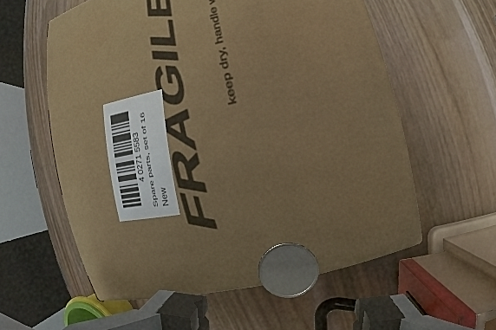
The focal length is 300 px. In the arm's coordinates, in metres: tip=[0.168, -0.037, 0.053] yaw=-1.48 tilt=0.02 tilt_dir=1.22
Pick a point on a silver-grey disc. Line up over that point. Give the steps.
Silver-grey disc: at (279, 272)
Spot straight below the gripper: (283, 282)
Error right in the image ≈ -0.002 m
Error up in the image ≈ 0.005 m
Image right, in the arm's axes = (cos(yaw), sin(yaw)) = (cos(-1.48), sin(-1.48)) = (0.091, -0.996)
Image up, in the arm's axes = (-sin(yaw), cos(yaw)) = (0.996, 0.091)
Move = error right * image right + error up * image up = -0.002 * (0.091, -0.996) + 0.005 * (0.996, 0.091) = (0.005, 0.002) m
Target = tip + move = (0.168, -0.037) + (0.005, 0.002) = (0.173, -0.035) m
Length of the move = sqrt(0.005^2 + 0.002^2) = 0.005 m
Already lined up (within 0.02 m)? 0.005 < 0.02, so yes
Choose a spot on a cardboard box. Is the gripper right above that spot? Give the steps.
Cardboard box: at (153, 166)
Spot straight below the gripper: (283, 282)
Error right in the image ≈ -0.051 m
Error up in the image ≈ 0.046 m
Image right, in the arm's axes = (cos(yaw), sin(yaw)) = (cos(-1.48), sin(-1.48)) = (0.091, -0.996)
Image up, in the arm's axes = (-sin(yaw), cos(yaw)) = (0.996, 0.091)
Move = error right * image right + error up * image up = -0.051 * (0.091, -0.996) + 0.046 * (0.996, 0.091) = (0.041, 0.055) m
Target = tip + move = (0.168, -0.037) + (0.041, 0.055) = (0.209, 0.018) m
Length of the move = sqrt(0.041^2 + 0.055^2) = 0.069 m
Lined up (within 0.02 m)? 0.069 >= 0.02, so no
